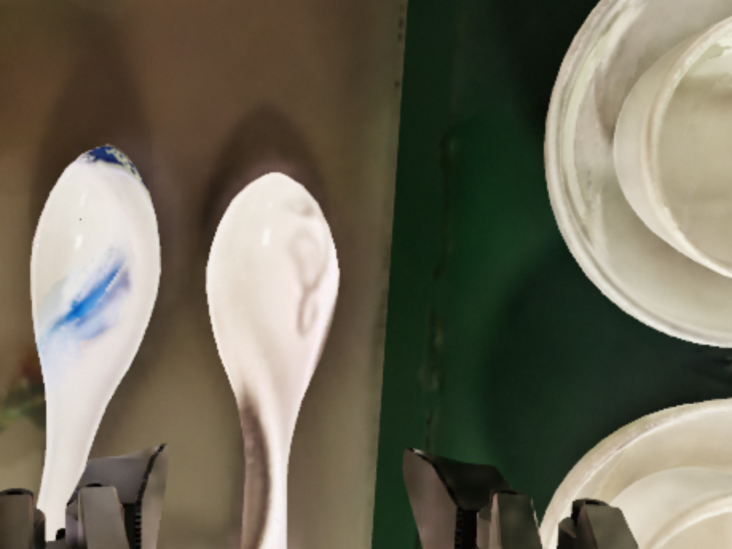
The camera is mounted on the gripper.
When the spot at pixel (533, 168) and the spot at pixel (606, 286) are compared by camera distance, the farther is the spot at pixel (533, 168).
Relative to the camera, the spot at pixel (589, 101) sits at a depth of 12 inches.
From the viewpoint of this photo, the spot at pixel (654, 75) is 11 inches away.
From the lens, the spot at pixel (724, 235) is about 12 inches away.
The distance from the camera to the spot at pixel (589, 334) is 13 inches.
